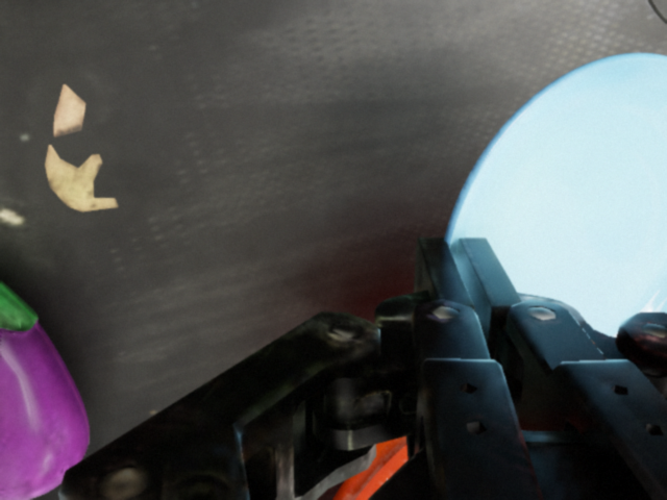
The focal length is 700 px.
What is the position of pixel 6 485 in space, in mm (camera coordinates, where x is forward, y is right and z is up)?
(208, -97, -70)

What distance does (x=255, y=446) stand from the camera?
0.10 meters

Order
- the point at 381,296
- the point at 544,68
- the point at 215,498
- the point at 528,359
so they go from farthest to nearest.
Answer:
the point at 381,296 > the point at 544,68 > the point at 528,359 > the point at 215,498

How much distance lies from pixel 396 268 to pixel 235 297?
2.37 inches

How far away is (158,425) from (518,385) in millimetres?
69

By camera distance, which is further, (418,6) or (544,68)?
(544,68)

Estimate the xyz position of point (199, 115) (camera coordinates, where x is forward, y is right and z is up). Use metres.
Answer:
(0.215, -0.041, 0.042)

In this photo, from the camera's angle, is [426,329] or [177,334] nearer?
[426,329]

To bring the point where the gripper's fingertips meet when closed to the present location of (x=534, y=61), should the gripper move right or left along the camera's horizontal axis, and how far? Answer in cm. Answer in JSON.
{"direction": "right", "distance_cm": 4.0}

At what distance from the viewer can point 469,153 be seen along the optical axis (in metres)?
0.25

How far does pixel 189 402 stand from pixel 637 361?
2.95 inches

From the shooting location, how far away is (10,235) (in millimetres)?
216

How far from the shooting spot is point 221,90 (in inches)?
8.43

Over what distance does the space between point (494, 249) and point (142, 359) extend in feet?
0.44

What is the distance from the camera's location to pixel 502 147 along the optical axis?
16.4 centimetres

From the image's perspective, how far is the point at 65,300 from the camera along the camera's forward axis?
22.9 cm

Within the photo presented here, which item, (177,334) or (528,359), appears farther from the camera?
(177,334)

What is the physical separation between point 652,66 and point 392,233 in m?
0.11

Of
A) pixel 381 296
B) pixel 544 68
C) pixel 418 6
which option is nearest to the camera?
pixel 418 6

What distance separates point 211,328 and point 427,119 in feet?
0.34

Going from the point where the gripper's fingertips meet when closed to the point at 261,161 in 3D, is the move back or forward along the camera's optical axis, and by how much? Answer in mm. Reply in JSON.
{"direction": "forward", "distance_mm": 55}

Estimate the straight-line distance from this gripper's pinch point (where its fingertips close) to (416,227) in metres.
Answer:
0.08

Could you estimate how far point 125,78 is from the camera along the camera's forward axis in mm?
205

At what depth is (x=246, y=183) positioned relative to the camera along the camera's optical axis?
0.23 metres

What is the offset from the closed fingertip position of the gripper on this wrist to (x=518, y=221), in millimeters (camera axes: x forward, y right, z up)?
(9, 20, 13)

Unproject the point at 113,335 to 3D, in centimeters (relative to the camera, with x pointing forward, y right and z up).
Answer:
(23.9, -7.5, -2.9)

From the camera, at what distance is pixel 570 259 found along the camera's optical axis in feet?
0.63
